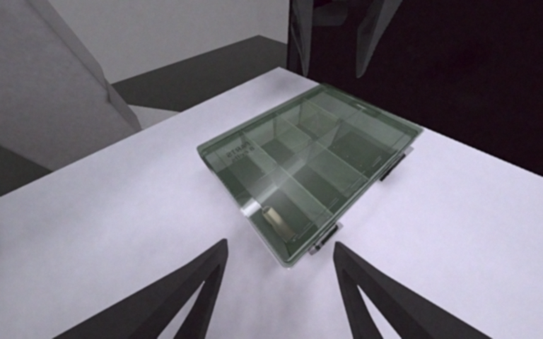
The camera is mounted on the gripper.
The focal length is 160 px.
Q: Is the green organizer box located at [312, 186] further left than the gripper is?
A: no
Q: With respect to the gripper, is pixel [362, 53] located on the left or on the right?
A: right
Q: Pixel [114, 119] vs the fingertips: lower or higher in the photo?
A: higher
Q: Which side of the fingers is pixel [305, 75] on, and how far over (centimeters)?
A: right by 3.1 centimeters
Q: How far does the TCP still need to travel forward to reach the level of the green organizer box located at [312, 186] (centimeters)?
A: approx. 3.5 centimeters
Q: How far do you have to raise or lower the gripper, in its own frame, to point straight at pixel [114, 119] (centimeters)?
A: up by 7.7 centimeters
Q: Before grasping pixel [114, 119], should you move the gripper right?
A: no
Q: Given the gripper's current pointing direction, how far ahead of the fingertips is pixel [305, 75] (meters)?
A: approx. 0.163 meters
